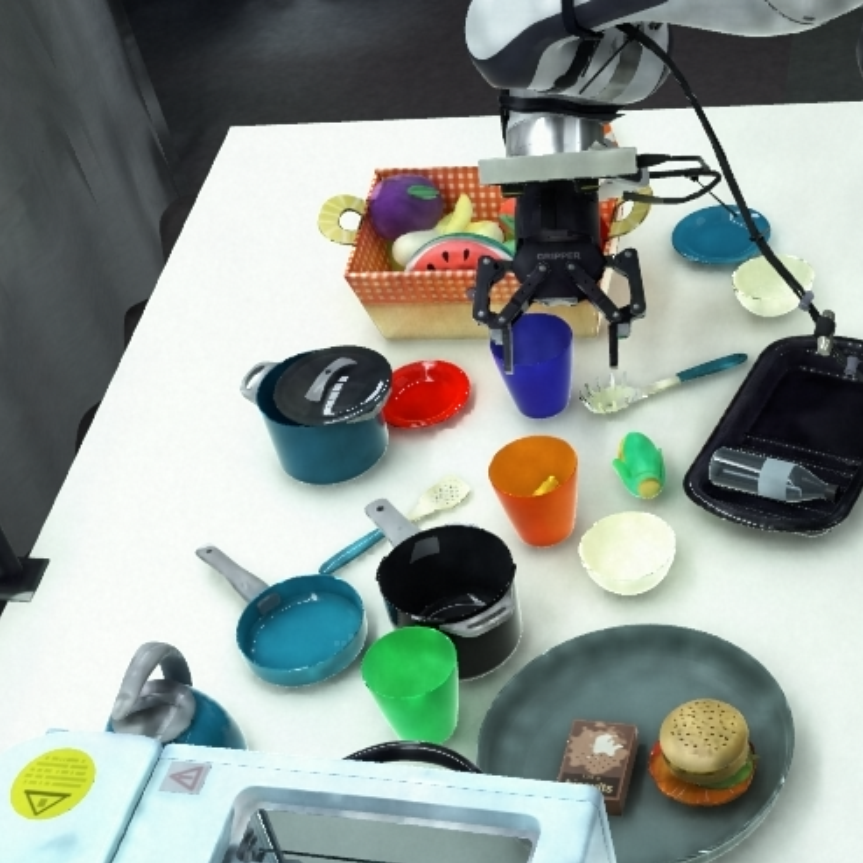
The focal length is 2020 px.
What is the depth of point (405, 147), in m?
2.307
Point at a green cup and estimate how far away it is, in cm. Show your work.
Location: (408, 659)
Edge pixels: (365, 685), (458, 685)
Apparent size = 458 - 365 = 93 px
True size ≈ 7.7 cm
Distance from the camera = focal length * true size / apparent size = 2020 * 7.7 / 93 = 167.2 cm
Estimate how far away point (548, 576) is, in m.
1.776
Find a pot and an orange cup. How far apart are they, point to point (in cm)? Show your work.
Pot: at (464, 604), depth ≈ 176.8 cm
Orange cup: at (526, 459), depth ≈ 180.6 cm
Difference across the image ≈ 13.9 cm
Depth difference = 180.6 - 176.8 = 3.8 cm
Distance = sqrt(difference across the image^2 + depth difference^2) = sqrt(13.9^2 + 3.8^2) = 14.4 cm
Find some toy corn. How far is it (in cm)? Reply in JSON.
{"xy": [632, 466], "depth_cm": 180.3}
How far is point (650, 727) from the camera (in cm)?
162.6
